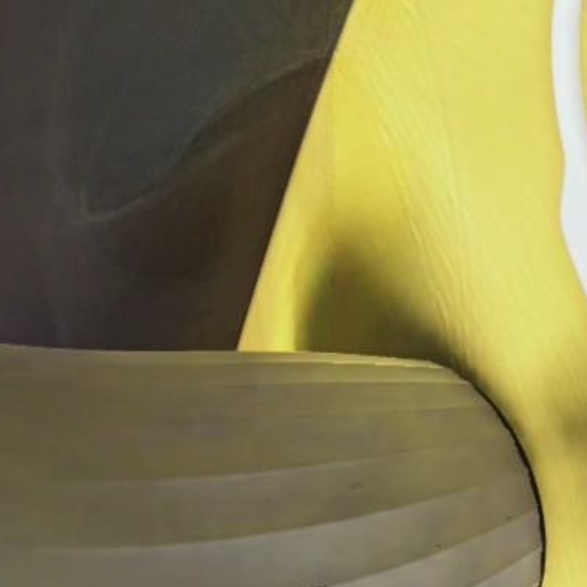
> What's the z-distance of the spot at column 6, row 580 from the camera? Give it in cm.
7.1 cm
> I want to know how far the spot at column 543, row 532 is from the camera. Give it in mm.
131 mm
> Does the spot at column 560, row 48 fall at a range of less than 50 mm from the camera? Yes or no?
no
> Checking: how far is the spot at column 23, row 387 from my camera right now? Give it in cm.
11.8 cm
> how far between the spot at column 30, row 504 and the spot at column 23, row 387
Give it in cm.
4.4 cm
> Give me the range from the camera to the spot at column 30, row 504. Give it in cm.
8.7 cm
